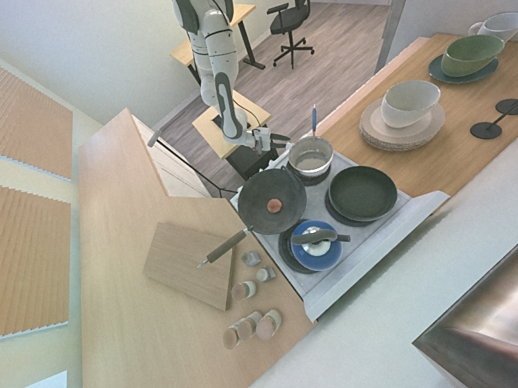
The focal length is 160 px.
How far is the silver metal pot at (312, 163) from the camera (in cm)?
67.3
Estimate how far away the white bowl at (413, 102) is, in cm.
59.4
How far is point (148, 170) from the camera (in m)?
1.097
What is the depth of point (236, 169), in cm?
146.3
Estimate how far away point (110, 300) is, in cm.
77.4
